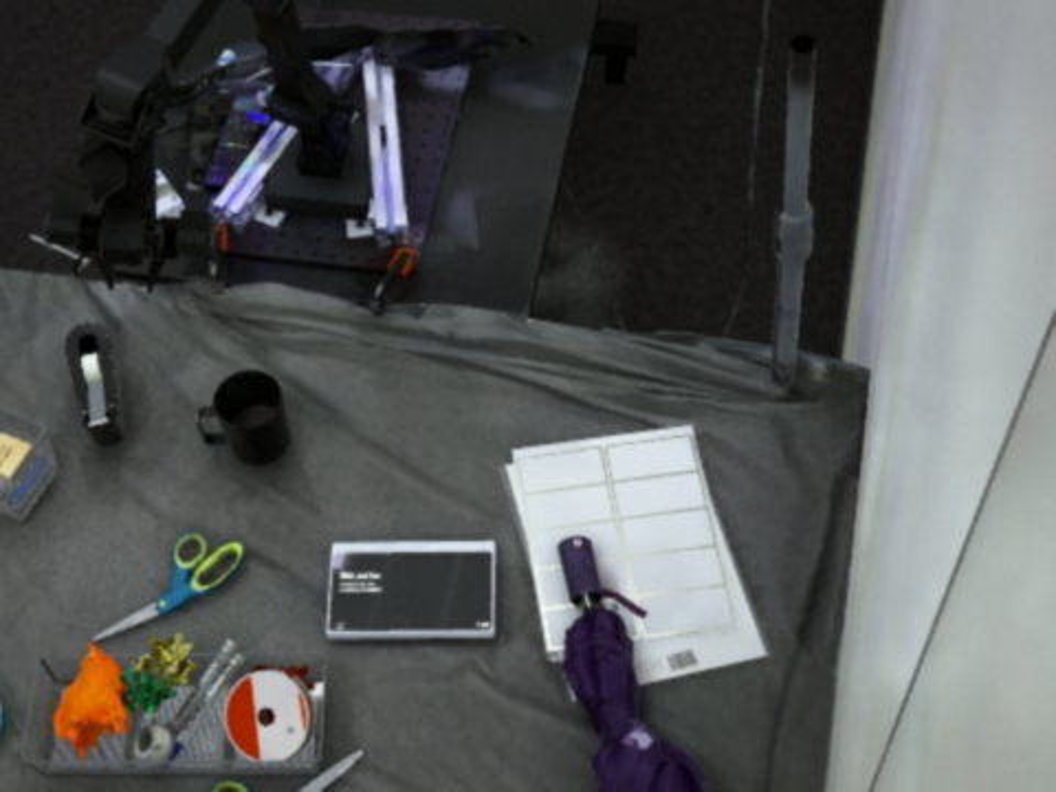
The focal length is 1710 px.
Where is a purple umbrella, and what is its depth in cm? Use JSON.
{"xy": [630, 749], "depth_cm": 177.9}
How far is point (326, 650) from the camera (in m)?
1.953
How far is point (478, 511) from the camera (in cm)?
202.6
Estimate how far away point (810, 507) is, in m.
1.976
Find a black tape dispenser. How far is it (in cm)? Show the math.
Position in the image: (97, 403)
Opposite edges: (83, 323), (113, 444)
Size in pixels = sqrt((113 - 83)^2 + (444 - 323)^2) = 125 px
True size: about 16.2 cm
Distance from the camera = focal length * true size / size in pixels = 1710 * 16.2 / 125 = 221.6 cm
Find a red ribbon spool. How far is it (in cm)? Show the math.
Position in the image: (284, 727)
Opposite edges: (224, 715), (316, 715)
Size in pixels = 316 - 224 = 92 px
True size: about 10.1 cm
Distance from the camera = focal length * true size / size in pixels = 1710 * 10.1 / 92 = 187.7 cm
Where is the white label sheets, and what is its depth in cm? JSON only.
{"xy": [632, 518], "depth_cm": 199.1}
